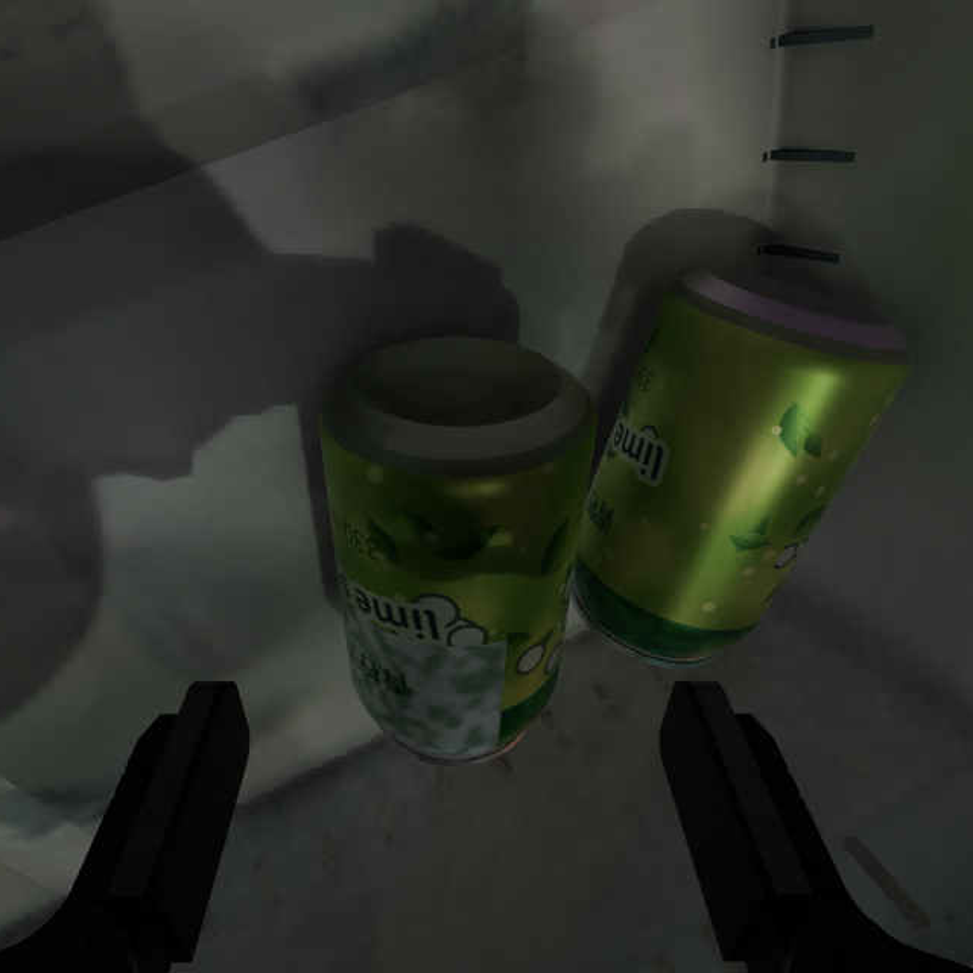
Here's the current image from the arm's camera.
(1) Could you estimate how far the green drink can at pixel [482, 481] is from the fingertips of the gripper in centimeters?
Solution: approx 4.1 cm
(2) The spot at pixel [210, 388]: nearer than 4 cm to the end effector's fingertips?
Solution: no
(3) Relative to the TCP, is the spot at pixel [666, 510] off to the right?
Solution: yes
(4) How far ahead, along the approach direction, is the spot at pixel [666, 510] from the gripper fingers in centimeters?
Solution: 6.3 cm in the pointing direction.
